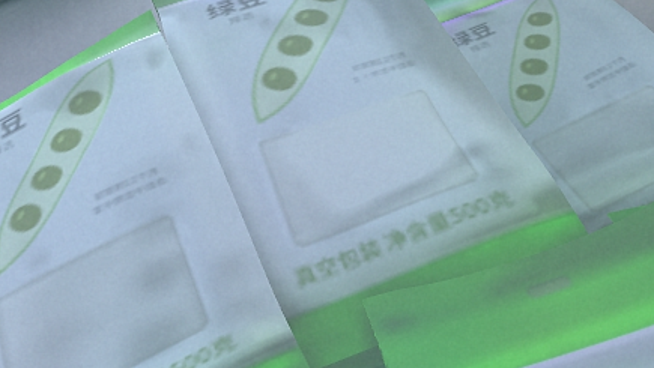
Q1. How far is the point at <520, 182> away from the point at <576, 344> in centimetres? A rough figure will do. Leave out the unit.
A1. 7

Q2. Kindly provide the distance between the point at <462, 36> and the point at <504, 104>. Answer in centimetres. A rough figure will do. Leave out the unit.
A2. 7

Q3. whats closer to the camera the point at <576, 344> or the point at <134, 205>
A3. point at <576, 344>

Q4. What's the camera's distance to the point at <520, 182> in centimetres? A rough figure will do. Leave out the unit.
A4. 27

Q5. farther from camera: the point at <96, 284> than the point at <504, 104>? (Y/N)
A5. N

Q6. How distant is the point at <134, 205> from the point at <96, 284> in centimetres? A rough figure will do. Leave out the unit.
A6. 4

Q7. Would you say the point at <594, 96> lies more than 30 cm from where the camera is? (Y/N)
A7. Y

Q8. If I'm looking through this camera, how far away is the point at <462, 36> in centimetres? A rough figure will do. Leave out the unit.
A8. 46

